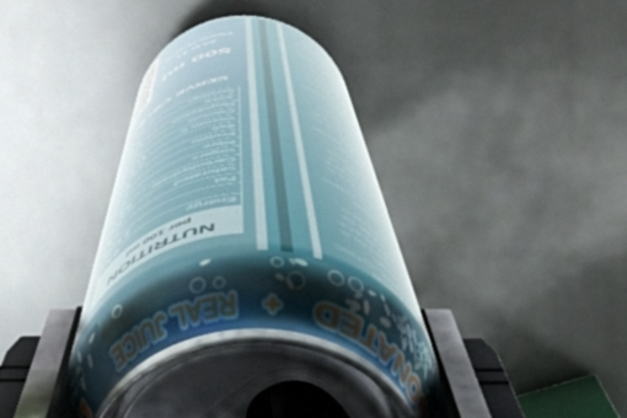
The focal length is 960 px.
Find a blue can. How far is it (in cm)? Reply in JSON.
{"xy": [266, 283], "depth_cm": 14.6}
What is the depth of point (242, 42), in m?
0.250
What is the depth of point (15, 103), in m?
0.305
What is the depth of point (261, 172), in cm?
17.5
